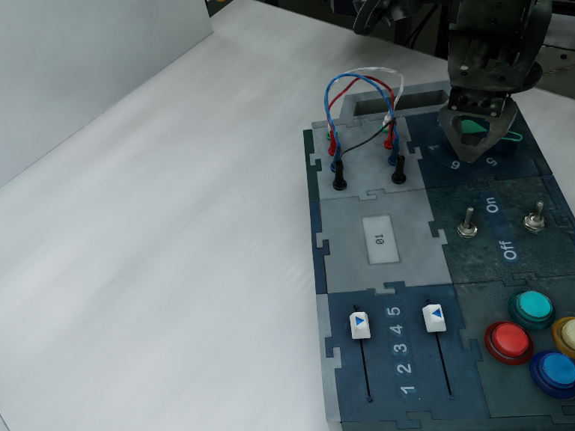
[request] the spot at pixel (x=315, y=215) or the spot at pixel (x=296, y=20) nearer to camera
[reply] The spot at pixel (x=315, y=215) and the spot at pixel (x=296, y=20) differ in depth, and the closer of them is the spot at pixel (x=315, y=215).
[request] the spot at pixel (x=554, y=430) or the spot at pixel (x=207, y=352) nearer to camera
[reply] The spot at pixel (x=554, y=430) and the spot at pixel (x=207, y=352) differ in depth, and the closer of them is the spot at pixel (x=554, y=430).
[request] the spot at pixel (x=562, y=124) or the spot at pixel (x=125, y=366) nearer to camera
[reply] The spot at pixel (x=562, y=124) and the spot at pixel (x=125, y=366) differ in depth, and the closer of them is the spot at pixel (x=125, y=366).
[request] Check: the spot at pixel (x=158, y=305) nearer than 1100 mm to camera? (Y/N)
[reply] Y
[request] I need the actual distance from the spot at pixel (x=158, y=305) to the spot at pixel (x=125, y=366), not the on-screen one. I need it in millimetres.
[reply] As the crow flies, the spot at pixel (x=158, y=305) to the spot at pixel (x=125, y=366) is 72 mm.
[request] What's the as-the-crow-flies distance from the spot at pixel (x=554, y=430) to the spot at pixel (x=296, y=20) (millimetres)?
[reply] The distance separating the spot at pixel (x=554, y=430) and the spot at pixel (x=296, y=20) is roughly 697 mm.
[request] Work out how far the spot at pixel (x=315, y=215) is from the spot at pixel (x=207, y=352). I need it in millimetres.
[reply] A string stretched from the spot at pixel (x=315, y=215) to the spot at pixel (x=207, y=352) would measure 181 mm.
